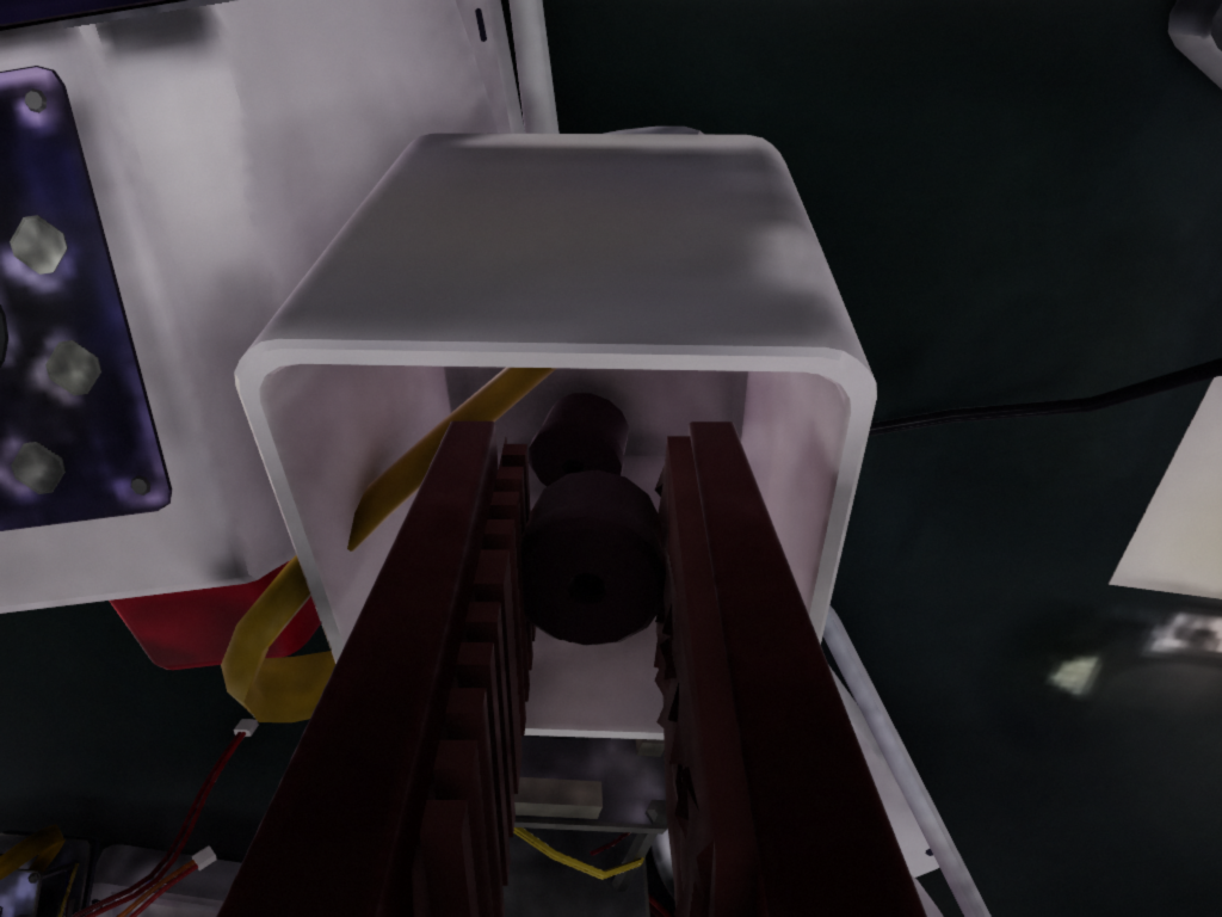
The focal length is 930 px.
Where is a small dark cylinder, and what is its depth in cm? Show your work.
Location: (597, 597)
Opposite edges: (593, 470), (593, 645)
Apparent span = 645 − 470 = 175 px
Real span ≈ 1.5 cm
Distance = focal length × real span / apparent span = 930 × 1.5 / 175 = 8.0 cm
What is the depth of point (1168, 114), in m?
0.27
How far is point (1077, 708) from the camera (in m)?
0.38
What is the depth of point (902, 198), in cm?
28.1
